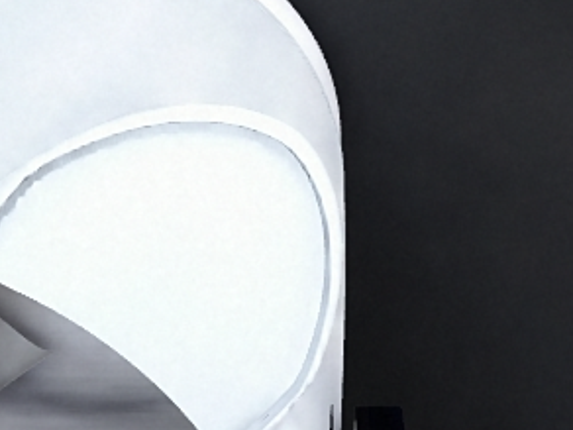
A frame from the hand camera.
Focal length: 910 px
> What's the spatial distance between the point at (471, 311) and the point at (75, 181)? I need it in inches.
8.9 in
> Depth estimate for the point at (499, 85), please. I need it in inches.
10.9 in
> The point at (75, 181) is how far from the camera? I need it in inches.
4.0 in
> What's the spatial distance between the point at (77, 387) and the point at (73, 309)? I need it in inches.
6.8 in
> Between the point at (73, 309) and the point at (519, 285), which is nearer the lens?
the point at (73, 309)
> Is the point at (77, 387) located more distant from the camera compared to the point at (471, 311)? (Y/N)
N
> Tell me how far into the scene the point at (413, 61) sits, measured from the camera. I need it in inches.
10.8 in
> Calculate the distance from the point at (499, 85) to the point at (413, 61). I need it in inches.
1.1 in
